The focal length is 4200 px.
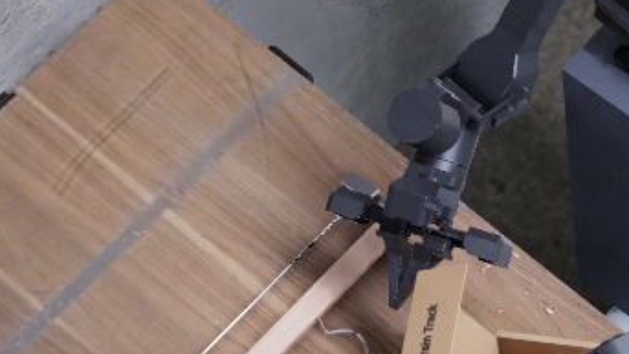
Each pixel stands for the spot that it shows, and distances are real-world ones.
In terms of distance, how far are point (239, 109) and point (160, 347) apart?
29.4 cm

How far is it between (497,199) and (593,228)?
24.79 inches

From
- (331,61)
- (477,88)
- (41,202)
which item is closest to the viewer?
(477,88)

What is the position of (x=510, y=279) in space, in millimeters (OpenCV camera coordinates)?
(205, 107, 4394)

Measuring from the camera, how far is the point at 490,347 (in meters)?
4.281

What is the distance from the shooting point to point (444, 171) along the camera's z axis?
13.824 feet

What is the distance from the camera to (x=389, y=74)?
531.3 centimetres

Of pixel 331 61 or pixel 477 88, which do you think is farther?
pixel 331 61

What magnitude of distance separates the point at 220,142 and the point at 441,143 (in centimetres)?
39.9

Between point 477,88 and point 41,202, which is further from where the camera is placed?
point 41,202

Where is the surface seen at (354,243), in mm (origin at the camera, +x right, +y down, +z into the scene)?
(42, 69, 4413)

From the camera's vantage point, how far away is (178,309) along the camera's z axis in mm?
4412

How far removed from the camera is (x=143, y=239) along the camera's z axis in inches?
175.43

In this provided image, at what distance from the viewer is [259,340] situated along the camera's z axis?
14.333 ft

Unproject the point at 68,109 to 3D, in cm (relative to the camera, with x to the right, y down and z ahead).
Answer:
(-26.6, -7.3, 454.1)

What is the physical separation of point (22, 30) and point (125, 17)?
0.435ft

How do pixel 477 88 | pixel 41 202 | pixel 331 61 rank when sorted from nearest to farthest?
pixel 477 88 < pixel 41 202 < pixel 331 61

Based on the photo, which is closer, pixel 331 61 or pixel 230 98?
pixel 230 98

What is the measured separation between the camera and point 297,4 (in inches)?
196.38

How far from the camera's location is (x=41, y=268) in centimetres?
445.0

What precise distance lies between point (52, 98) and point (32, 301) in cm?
24.7

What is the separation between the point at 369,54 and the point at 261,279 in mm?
859

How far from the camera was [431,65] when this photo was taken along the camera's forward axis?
539.5 cm
